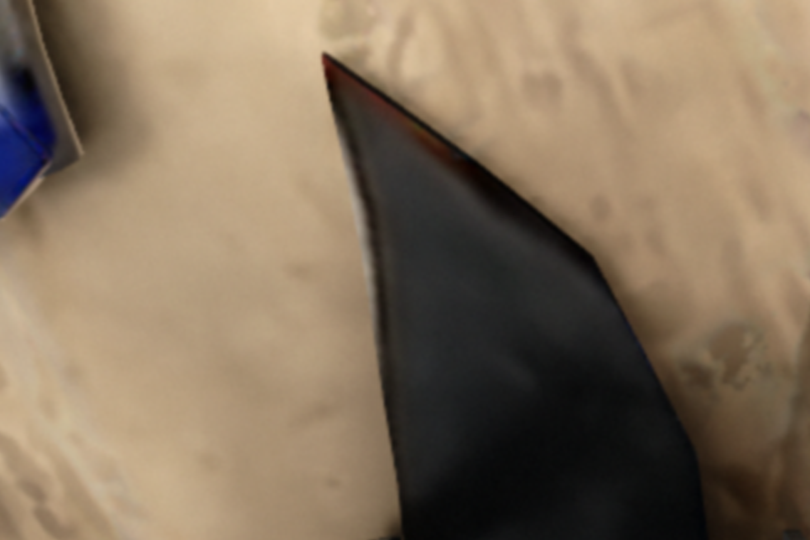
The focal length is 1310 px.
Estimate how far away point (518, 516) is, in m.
0.20
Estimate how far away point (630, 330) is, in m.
0.19
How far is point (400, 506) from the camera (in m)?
0.20
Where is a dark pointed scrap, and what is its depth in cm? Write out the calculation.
Location: (484, 318)
Edge pixels: (379, 368), (631, 328)
Size in the image = sqrt((631 - 379)**2 + (368 - 328)**2) = 255 px
True size ~ 3.7 cm
Distance from the camera = focal length * true size / size in the image = 1310 * 3.7 / 255 = 19.0 cm
